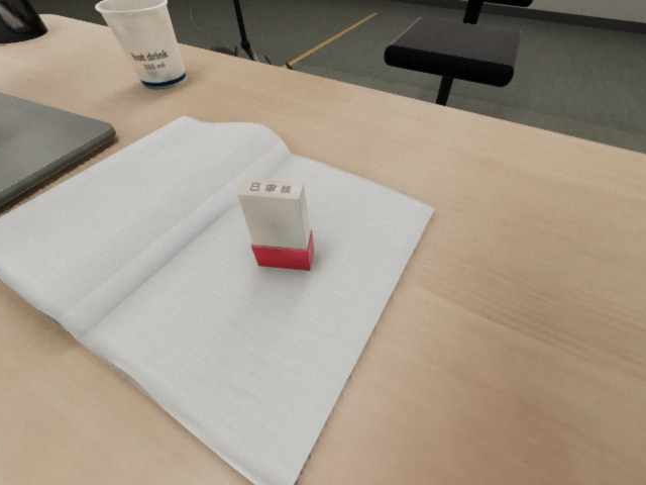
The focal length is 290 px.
larger camera distance the office chair at [483, 65] or the white paper cup at [142, 45]: the office chair
depth to the open white notebook at [281, 352]: 16.9 cm
farther from camera (the rectangular stamp at [268, 209] vs the point at [155, 165]): the point at [155, 165]
the point at [136, 403] camera depth: 16.0 cm
distance from camera to the point at [209, 335]: 17.8 cm
lens-to-point at [242, 34] distance: 126.4 cm
greater camera distance (the point at [183, 330], the point at [354, 403]): the point at [183, 330]
depth at the point at [482, 50]: 103.3 cm
